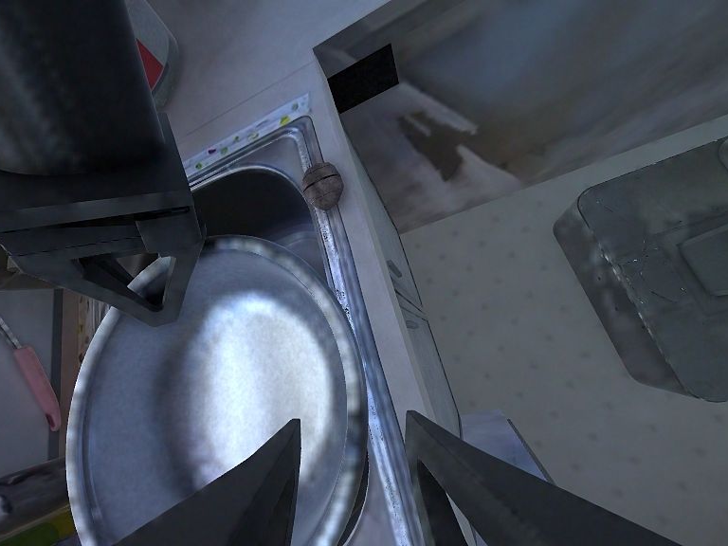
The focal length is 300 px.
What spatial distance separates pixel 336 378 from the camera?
160 mm

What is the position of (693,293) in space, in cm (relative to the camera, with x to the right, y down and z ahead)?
(67.3, 4.2, 69.2)

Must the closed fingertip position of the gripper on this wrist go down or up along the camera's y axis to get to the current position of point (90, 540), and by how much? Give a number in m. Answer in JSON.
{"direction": "down", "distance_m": 0.065}

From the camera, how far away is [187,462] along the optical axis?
165 millimetres

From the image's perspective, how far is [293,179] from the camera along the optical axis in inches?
13.08

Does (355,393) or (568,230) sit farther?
(568,230)

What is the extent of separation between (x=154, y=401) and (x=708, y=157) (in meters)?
1.09

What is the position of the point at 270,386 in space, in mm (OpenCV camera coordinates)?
(-61, 70, 176)

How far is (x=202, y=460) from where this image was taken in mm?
167

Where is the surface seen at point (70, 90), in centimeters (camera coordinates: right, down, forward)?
(-8.9, -5.4, 7.9)

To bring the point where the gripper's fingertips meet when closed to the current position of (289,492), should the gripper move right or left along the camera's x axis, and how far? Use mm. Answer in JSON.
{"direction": "left", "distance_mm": 17}

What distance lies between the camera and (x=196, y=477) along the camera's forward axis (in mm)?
161

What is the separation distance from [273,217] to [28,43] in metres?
0.43

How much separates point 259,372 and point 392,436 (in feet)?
0.45

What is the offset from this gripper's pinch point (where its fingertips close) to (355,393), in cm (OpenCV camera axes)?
(0.1, -1.0, 0.8)

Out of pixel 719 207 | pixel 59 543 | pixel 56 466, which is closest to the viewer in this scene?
pixel 59 543

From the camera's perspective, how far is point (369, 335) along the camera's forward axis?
0.27 meters

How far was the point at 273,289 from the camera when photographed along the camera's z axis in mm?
178

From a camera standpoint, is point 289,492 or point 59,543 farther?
point 59,543

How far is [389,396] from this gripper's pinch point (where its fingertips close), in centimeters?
16.9

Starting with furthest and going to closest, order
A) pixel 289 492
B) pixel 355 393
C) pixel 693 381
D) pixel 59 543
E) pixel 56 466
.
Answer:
pixel 693 381, pixel 56 466, pixel 59 543, pixel 355 393, pixel 289 492

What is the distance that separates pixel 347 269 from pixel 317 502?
192 millimetres

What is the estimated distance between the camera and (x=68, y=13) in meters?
0.07

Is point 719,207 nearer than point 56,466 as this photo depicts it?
No

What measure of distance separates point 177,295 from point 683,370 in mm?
919

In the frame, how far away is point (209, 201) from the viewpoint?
406mm

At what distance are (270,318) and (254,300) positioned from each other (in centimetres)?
1.6
